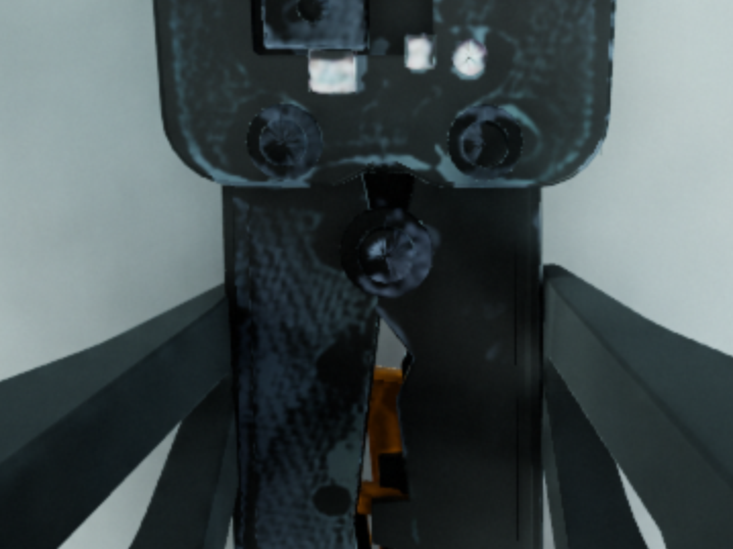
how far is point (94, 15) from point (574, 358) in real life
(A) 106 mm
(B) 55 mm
(A)
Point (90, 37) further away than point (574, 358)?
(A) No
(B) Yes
(B)
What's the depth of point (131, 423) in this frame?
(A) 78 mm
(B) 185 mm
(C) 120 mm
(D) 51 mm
(A)
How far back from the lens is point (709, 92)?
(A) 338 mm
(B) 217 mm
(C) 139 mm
(C)
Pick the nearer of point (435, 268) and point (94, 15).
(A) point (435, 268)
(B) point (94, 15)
(A)
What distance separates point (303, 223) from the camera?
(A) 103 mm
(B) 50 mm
(A)
